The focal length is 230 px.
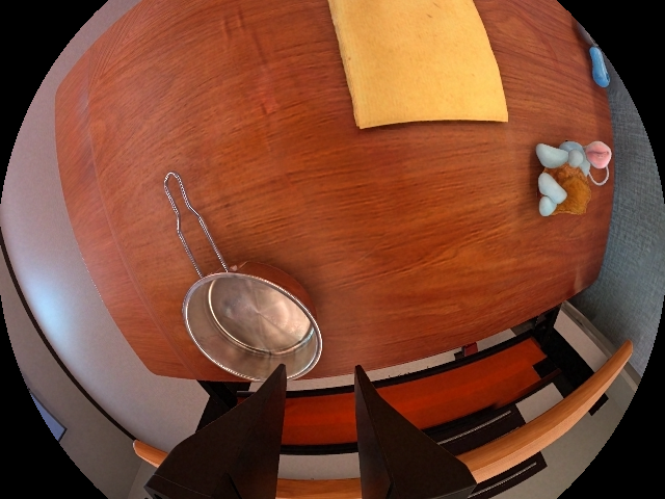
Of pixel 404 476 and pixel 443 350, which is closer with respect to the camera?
pixel 404 476

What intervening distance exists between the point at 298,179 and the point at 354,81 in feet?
0.22

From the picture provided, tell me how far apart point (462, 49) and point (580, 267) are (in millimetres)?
257

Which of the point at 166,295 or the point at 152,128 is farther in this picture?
the point at 166,295

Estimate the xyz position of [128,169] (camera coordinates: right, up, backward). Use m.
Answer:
(-0.157, 0.061, -0.121)

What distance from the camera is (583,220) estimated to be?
0.13m

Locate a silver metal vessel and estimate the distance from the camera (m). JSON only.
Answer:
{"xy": [262, 335], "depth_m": 0.171}

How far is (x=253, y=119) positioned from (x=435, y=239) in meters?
0.14

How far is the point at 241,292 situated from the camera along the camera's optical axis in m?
0.16

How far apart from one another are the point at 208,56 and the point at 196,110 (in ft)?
0.13

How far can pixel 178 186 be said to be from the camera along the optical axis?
12.8 cm

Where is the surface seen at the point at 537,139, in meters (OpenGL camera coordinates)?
(0.157, 0.084, -0.112)

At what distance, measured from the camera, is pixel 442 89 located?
10.2 centimetres

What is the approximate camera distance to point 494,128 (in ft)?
0.37

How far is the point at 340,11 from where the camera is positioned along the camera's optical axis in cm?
8.4

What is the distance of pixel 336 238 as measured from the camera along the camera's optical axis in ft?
0.47

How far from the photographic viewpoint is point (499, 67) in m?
0.10

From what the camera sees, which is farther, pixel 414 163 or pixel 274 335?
pixel 274 335
